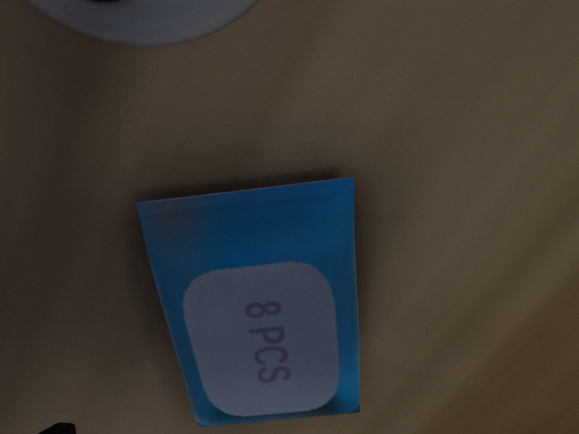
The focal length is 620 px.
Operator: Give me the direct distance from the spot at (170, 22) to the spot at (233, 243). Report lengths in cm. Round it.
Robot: 5 centimeters.
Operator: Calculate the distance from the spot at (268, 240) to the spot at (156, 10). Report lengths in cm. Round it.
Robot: 6 centimeters.
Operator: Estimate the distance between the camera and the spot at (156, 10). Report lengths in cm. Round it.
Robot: 13 centimeters.
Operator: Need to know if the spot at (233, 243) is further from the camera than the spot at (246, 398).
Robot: No.
